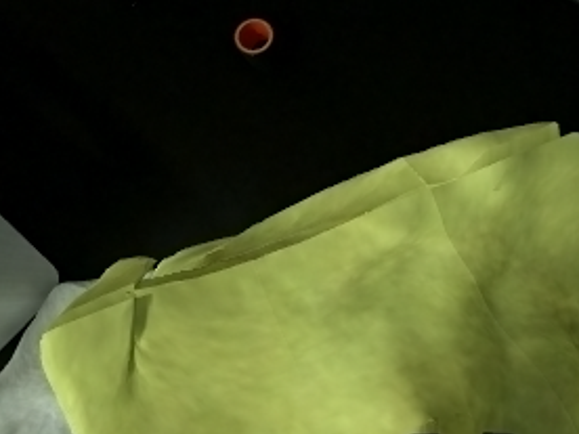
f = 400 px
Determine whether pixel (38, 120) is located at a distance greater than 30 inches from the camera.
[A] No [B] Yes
[A]
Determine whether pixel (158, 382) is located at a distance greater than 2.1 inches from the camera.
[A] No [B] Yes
[B]
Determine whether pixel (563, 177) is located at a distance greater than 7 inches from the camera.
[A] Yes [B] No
[B]
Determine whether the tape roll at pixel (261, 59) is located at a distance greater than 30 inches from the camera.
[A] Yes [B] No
[B]
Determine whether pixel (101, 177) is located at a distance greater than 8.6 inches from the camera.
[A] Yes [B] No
[A]
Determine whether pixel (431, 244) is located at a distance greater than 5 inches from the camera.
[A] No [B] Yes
[A]
